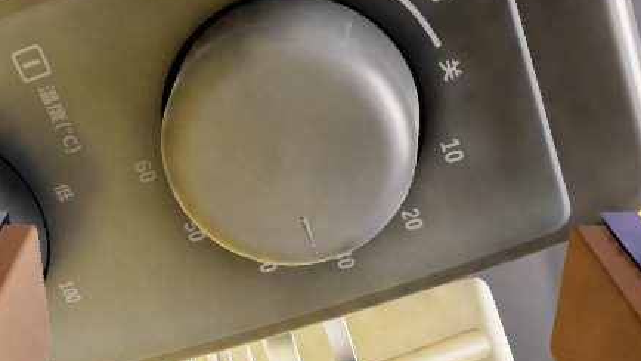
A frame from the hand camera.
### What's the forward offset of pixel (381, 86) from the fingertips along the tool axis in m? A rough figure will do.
0.03m

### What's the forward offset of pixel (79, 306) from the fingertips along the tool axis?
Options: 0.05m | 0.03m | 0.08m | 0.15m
0.05m

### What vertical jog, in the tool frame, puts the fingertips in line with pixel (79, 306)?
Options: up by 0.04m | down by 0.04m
down by 0.04m

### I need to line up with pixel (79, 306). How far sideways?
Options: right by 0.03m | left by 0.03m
left by 0.03m

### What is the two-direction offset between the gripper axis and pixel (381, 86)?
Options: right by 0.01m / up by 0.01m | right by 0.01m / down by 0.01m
right by 0.01m / up by 0.01m

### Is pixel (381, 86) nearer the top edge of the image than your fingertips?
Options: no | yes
yes

